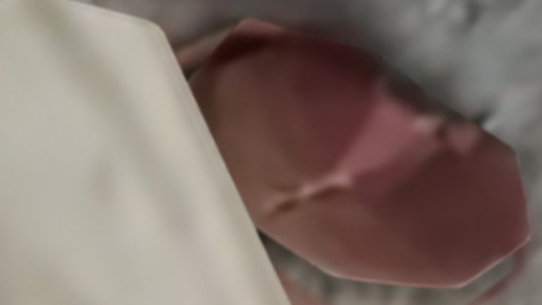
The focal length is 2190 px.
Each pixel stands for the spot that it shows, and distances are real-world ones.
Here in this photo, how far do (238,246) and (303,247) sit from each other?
200 millimetres

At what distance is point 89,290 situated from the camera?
30.5 centimetres

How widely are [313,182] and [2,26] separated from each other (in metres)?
0.213

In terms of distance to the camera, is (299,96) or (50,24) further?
(299,96)

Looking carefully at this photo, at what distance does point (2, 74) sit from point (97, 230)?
1.10 inches

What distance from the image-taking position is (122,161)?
312mm

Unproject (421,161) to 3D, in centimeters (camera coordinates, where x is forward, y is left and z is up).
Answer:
(52.8, -3.6, -0.2)

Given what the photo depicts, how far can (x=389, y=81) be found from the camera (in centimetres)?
53.9

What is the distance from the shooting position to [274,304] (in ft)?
1.001

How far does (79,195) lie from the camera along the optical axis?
310mm

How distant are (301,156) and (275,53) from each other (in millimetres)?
28

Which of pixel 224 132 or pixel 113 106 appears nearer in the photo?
pixel 113 106

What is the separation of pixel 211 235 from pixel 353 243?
205mm

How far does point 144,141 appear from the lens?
31.3 centimetres

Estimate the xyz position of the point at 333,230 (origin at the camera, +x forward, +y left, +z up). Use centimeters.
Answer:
(51.4, -1.5, -1.8)

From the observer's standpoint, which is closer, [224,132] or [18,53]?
[18,53]

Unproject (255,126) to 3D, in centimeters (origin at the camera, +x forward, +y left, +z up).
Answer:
(53.1, 0.4, 0.6)

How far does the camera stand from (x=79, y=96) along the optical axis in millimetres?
316

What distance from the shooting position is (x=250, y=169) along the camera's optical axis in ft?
1.712

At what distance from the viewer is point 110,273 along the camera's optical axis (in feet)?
1.005

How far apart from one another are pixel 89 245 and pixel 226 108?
0.740 feet
